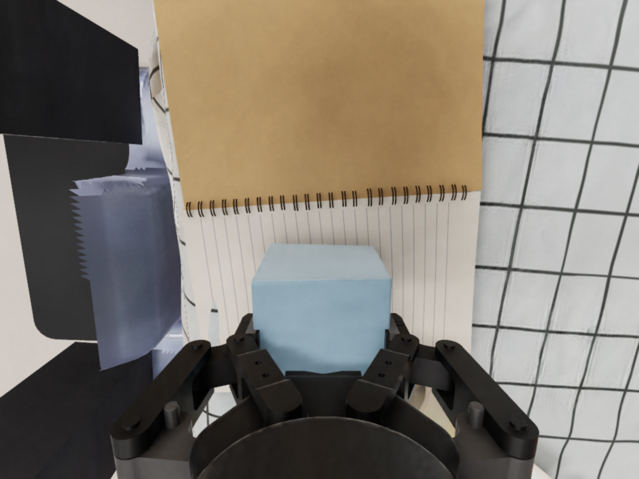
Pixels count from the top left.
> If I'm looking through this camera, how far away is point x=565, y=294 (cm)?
26.3 cm
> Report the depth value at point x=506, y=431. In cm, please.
10.9 cm
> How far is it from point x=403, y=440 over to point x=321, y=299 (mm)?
95 mm
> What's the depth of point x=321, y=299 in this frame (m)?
0.171 m
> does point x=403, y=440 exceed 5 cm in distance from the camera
yes
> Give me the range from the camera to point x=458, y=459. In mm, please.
104 mm
